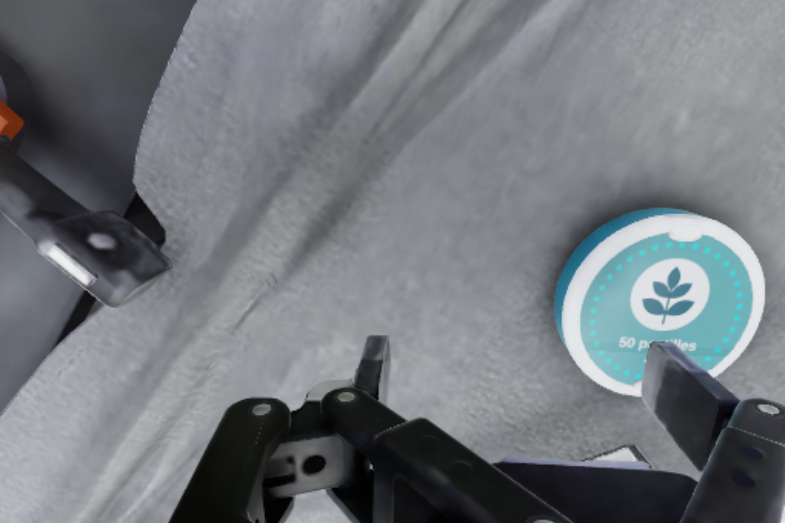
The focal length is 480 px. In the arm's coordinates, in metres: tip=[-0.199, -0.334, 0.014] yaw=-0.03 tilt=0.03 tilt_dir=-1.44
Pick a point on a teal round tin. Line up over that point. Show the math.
Teal round tin: pixel (642, 263)
Where the gripper would land: (494, 305)
Gap right in the image ≈ 0.051 m
Gap up in the image ≈ 0.028 m
Image right, in the arm's axes = (cos(yaw), sin(yaw)) = (cos(-0.03), sin(-0.03)) = (1.000, -0.030)
Image up, in the arm's axes = (-sin(yaw), cos(yaw)) = (0.030, 1.000)
Move = gap right × image right + gap up × image up = 0.051 × (1.000, -0.030) + 0.028 × (0.030, 1.000) = (0.052, 0.026) m
Target = tip + move = (-0.199, -0.334) + (0.052, 0.026) = (-0.147, -0.308) m
Length of the move = √(0.052² + 0.026²) = 0.058 m
Lined up already (within 0.02 m)? 0.058 ≥ 0.02, so no
